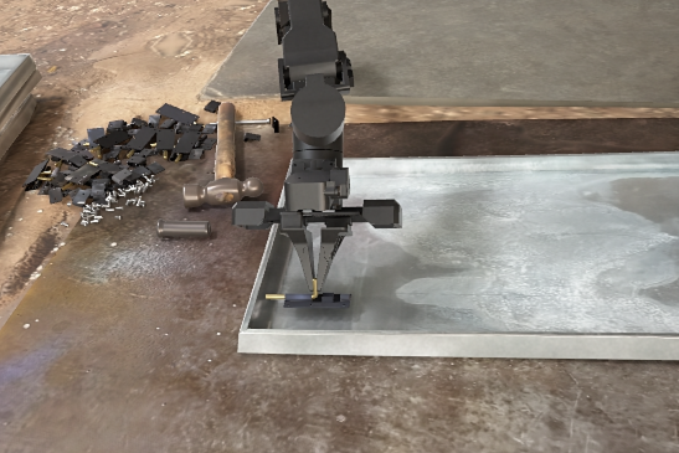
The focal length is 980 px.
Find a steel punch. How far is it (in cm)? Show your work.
Position in the image: (184, 226)
Opposite edges: (156, 228), (211, 228)
Size in the image = 211 - 156 = 55 px
Physical size ≈ 7.3 cm
Distance from the camera = focal length * physical size / size in the image = 980 * 7.3 / 55 = 130.1 cm
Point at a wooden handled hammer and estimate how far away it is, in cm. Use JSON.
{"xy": [195, 195], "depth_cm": 135.3}
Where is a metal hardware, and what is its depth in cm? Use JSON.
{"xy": [317, 300], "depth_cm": 110.8}
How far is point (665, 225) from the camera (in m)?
1.169
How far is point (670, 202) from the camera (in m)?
1.209
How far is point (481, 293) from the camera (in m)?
1.105
